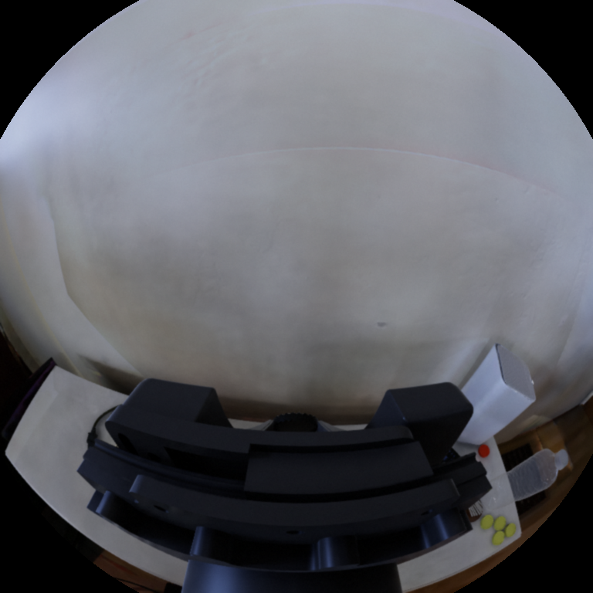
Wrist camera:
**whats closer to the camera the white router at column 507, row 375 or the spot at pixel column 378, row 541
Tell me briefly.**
The spot at pixel column 378, row 541 is nearer the lens.

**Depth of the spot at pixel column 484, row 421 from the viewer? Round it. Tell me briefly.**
Depth: 11in.

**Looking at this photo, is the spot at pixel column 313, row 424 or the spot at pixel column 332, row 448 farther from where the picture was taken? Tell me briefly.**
The spot at pixel column 313, row 424, it's more distant.

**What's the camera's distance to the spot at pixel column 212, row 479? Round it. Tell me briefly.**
It's 1in away.

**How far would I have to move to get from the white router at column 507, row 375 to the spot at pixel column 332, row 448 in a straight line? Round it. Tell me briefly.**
Just about 15in.

